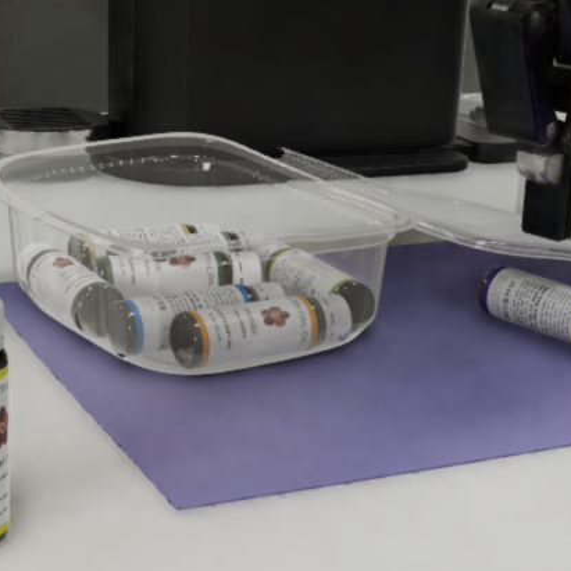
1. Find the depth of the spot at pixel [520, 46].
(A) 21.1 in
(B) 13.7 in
A
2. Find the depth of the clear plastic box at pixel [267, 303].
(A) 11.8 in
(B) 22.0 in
B
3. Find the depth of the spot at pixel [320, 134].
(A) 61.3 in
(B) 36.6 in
B
